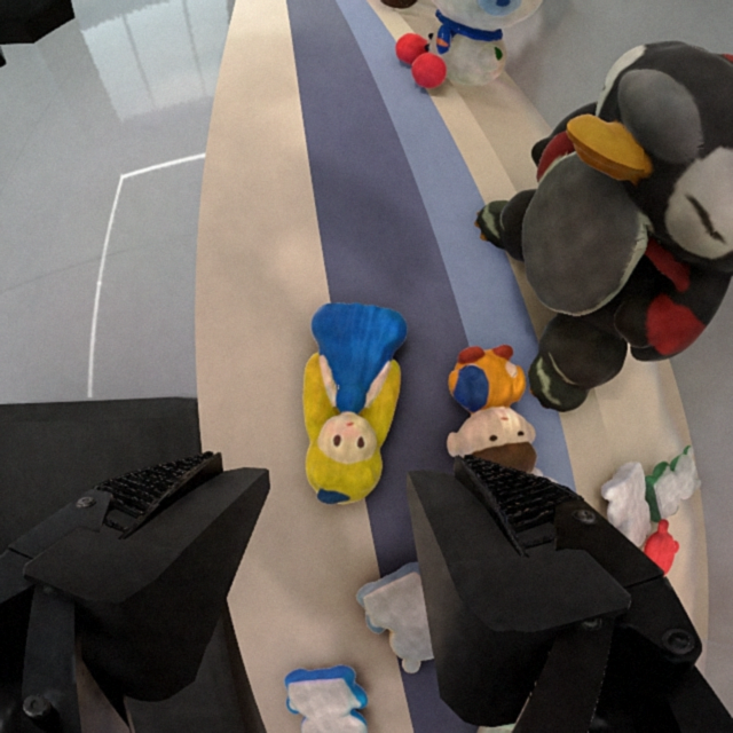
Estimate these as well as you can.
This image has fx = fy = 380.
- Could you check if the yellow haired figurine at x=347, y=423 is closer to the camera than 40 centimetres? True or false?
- True.
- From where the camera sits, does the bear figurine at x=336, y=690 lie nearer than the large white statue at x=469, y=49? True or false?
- True.
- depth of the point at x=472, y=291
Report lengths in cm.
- 22.5 centimetres.
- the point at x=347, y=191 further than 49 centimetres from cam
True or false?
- False.
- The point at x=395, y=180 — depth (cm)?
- 24.9 centimetres.
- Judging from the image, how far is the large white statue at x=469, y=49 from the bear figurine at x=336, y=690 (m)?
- 0.475 metres.
